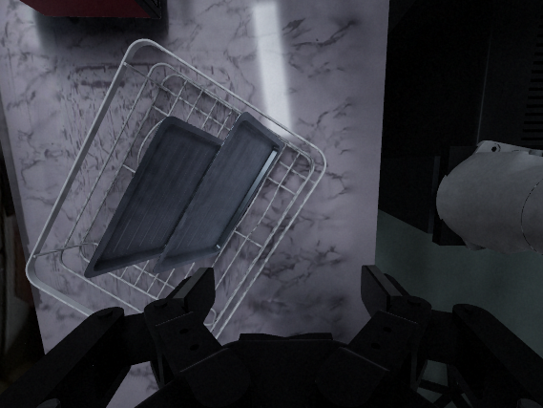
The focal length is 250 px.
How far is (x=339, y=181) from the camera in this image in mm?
434

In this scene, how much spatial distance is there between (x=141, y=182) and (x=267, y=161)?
186mm

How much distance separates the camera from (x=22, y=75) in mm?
441

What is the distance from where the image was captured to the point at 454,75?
555mm

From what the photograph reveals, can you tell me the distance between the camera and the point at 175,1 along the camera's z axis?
40.7 centimetres

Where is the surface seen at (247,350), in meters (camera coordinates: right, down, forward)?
(-0.007, 0.045, 0.076)

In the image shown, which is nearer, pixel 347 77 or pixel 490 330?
pixel 490 330

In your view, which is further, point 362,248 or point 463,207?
point 362,248

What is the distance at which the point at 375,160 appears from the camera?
1.393 ft

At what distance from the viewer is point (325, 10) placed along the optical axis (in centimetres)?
39.3

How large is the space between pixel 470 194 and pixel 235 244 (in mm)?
389

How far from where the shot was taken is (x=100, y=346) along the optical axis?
8.4 centimetres

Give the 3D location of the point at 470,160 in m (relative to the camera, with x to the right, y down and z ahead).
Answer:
(0.324, -0.071, 0.384)

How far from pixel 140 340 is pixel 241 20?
46.2cm

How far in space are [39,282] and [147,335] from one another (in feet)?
1.423

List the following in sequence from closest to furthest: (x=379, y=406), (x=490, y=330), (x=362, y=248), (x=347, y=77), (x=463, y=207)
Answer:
(x=379, y=406) < (x=490, y=330) < (x=463, y=207) < (x=347, y=77) < (x=362, y=248)

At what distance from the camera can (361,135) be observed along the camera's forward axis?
0.420 metres

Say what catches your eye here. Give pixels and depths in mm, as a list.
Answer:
- white wire rack (120,70): 335 mm
- grey ribbed tray (207,214): 352 mm
